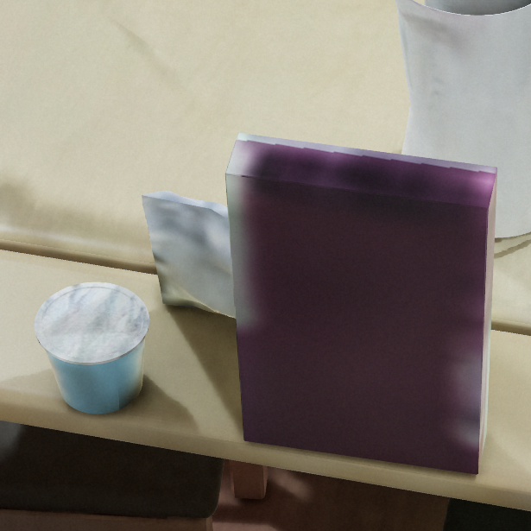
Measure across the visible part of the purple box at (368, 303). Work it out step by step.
Actual size ~ 20.8 cm
Opposite edges: (234, 298), (491, 309)
Size in pixels = sqrt((491 - 234)**2 + (309 - 298)**2) = 257 px
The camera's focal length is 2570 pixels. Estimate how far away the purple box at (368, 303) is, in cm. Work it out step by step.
Distance = focal length * actual size / size in pixels = 2570 * 20.8 / 257 = 208.0 cm
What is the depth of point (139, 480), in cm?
253.1
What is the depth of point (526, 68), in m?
2.185
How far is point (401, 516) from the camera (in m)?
3.091
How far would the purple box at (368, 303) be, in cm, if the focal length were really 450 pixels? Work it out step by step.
Distance = focal length * actual size / size in pixels = 450 * 20.8 / 257 = 36.4 cm
